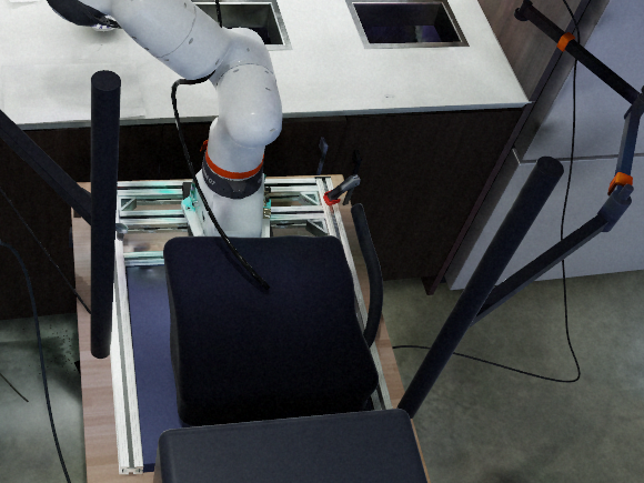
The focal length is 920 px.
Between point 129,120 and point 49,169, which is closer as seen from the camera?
point 49,169

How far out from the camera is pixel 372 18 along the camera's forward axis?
94.03 inches

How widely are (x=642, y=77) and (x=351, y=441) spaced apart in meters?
1.272

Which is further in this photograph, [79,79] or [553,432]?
[553,432]

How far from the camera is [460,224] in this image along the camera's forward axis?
262.3 centimetres

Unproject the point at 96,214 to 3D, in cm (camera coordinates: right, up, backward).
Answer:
(-33.6, 4.0, -136.7)

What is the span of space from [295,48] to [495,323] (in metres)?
1.181

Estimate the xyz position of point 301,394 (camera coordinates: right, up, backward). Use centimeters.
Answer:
(-3.5, -26.3, -157.0)

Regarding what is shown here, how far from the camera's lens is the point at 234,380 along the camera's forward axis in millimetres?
1547

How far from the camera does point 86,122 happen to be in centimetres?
191.9

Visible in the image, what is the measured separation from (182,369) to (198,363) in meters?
0.031

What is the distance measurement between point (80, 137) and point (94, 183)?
69.3cm

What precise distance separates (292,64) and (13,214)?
2.396ft

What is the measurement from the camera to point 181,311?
162.6 cm

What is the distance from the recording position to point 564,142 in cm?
236.5

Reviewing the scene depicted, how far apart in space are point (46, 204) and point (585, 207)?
4.924ft

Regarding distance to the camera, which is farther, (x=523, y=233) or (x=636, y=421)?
(x=636, y=421)

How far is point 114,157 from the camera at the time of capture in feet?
4.186

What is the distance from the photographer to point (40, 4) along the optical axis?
2.098 metres

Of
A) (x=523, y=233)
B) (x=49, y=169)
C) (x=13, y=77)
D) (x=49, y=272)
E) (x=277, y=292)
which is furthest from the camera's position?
(x=49, y=272)

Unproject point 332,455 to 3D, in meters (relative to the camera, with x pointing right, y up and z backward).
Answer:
(0.017, -0.341, -1.453)

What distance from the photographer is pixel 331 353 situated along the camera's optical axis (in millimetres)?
1619

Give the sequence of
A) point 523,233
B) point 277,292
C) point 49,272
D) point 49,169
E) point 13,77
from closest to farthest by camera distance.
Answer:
1. point 523,233
2. point 49,169
3. point 277,292
4. point 13,77
5. point 49,272
